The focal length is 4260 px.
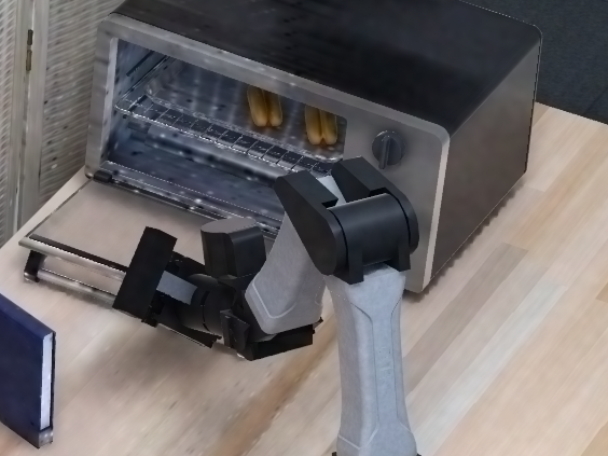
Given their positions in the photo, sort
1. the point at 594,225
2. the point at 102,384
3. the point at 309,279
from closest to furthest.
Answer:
the point at 309,279
the point at 102,384
the point at 594,225

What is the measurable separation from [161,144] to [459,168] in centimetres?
35.9

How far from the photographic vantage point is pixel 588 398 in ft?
14.751

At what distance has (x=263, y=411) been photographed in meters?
4.437

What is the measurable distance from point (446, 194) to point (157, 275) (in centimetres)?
40.1

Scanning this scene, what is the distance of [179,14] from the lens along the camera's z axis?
4.654 m

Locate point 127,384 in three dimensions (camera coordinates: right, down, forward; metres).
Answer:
(-0.184, 0.164, 4.459)

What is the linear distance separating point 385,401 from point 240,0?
75.7cm

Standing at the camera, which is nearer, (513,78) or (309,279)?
(309,279)

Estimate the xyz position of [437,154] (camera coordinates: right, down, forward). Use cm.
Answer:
(14.1, -7.8, 451.4)

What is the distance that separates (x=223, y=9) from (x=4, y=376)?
0.550 metres

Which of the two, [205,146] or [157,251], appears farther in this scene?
[205,146]

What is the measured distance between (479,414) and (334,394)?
15.3 cm

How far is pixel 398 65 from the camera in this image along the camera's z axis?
4.609 meters

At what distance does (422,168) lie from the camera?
453.0cm

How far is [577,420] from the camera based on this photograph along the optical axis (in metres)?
4.462

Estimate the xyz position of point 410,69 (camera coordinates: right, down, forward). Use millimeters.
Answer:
(114, -171, 4604)

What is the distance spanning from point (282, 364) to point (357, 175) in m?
0.482

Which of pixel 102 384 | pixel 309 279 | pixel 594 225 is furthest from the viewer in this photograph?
pixel 594 225

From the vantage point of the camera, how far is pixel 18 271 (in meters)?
4.614

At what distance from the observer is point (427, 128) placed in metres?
4.512

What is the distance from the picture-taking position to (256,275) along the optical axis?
421.2 centimetres

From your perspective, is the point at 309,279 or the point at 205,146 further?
the point at 205,146
